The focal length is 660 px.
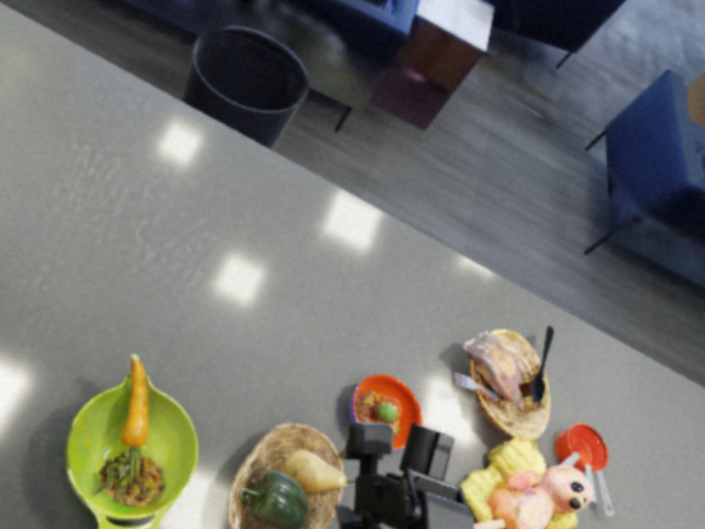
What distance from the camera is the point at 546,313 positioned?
1.561 metres

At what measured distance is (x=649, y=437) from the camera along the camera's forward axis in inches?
58.86

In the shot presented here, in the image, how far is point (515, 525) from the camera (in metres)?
1.147

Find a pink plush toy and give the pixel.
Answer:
(542, 502)

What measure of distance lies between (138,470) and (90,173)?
0.580 m

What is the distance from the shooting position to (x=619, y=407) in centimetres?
150.3

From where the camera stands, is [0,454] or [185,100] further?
[185,100]

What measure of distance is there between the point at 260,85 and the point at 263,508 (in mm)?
1531

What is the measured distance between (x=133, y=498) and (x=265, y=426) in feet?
0.815

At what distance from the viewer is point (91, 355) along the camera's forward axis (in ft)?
3.412

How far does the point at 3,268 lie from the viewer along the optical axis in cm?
104.7

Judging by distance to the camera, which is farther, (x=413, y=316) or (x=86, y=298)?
(x=413, y=316)

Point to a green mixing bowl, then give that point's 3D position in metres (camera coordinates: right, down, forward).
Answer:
[111, 414], at (-0.371, 0.231, 0.978)

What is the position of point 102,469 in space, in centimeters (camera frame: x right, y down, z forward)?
(-37.3, 30.5, 95.0)

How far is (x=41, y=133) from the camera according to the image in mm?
1213

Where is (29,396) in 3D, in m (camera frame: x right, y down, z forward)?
(-0.496, 0.203, 0.966)

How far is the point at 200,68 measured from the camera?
6.660 feet

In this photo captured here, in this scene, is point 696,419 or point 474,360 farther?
point 696,419

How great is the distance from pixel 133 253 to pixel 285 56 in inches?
43.16
